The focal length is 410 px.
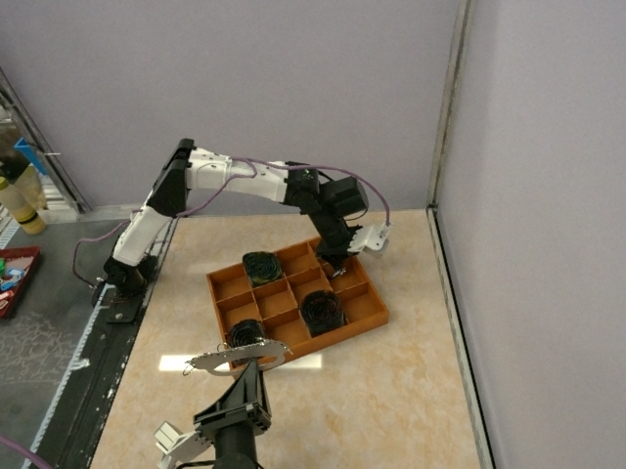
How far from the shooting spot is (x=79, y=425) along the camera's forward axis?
815 mm

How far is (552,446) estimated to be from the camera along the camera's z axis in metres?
0.55

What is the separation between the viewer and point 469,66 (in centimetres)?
84.9

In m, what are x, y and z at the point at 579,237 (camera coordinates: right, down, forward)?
(0.300, 0.004, 0.467)

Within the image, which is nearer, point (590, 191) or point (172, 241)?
point (590, 191)

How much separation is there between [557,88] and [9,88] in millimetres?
1130

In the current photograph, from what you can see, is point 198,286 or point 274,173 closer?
point 274,173

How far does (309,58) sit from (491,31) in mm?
374

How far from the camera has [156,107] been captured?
1020 millimetres

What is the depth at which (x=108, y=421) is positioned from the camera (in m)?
0.82

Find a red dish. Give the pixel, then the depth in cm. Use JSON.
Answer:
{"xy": [29, 263], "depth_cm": 112.7}

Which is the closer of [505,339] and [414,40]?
[505,339]

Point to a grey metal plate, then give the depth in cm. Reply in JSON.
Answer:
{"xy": [201, 363], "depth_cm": 62.2}

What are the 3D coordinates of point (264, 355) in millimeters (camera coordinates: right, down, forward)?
(-73, 181, 622)

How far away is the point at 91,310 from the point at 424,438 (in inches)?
31.53

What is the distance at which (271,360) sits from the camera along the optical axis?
2.743ft

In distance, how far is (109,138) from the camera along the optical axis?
1092mm

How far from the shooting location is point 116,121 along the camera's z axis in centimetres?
105.3

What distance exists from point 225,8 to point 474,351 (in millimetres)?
883

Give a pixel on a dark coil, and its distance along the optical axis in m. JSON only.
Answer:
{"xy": [329, 308], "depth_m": 0.879}
